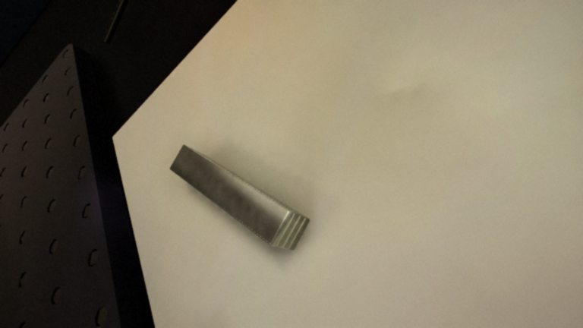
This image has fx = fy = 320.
Of the point at column 376, row 108 and the point at column 410, row 326, the lower depth value goes to the point at column 410, row 326.
The actual distance between the point at column 376, row 108 and the point at column 284, row 154 is close to 3.1 cm.
The point at column 522, row 139 lies at roughly 6.9 cm from the camera.
Along the camera's viewing axis, the point at column 215, row 315 is 9.5 cm out.
The point at column 284, row 154 appears at a camera distance of 10.2 cm.
The range from the camera to the point at column 321, row 10 is 11.6 cm.
The camera is separated from the point at column 547, row 139 by 6.7 cm.
The distance from the point at column 522, row 139 to the point at column 410, row 326 is 4.7 cm.
